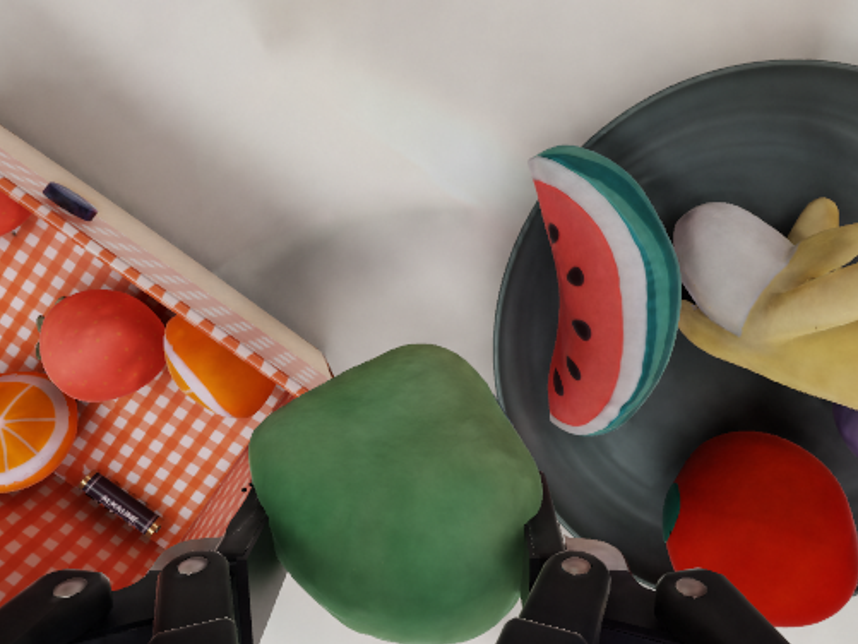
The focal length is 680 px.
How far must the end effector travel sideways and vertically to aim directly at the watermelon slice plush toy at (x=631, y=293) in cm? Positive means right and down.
[+8.1, -3.0]
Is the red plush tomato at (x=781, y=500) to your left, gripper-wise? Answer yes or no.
no
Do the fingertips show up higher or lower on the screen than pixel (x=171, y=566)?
higher
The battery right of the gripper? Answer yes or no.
no
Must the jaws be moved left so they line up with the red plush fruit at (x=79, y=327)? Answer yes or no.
yes
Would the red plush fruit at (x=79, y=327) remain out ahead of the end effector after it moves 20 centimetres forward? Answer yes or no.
no
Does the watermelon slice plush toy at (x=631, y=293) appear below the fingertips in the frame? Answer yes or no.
no
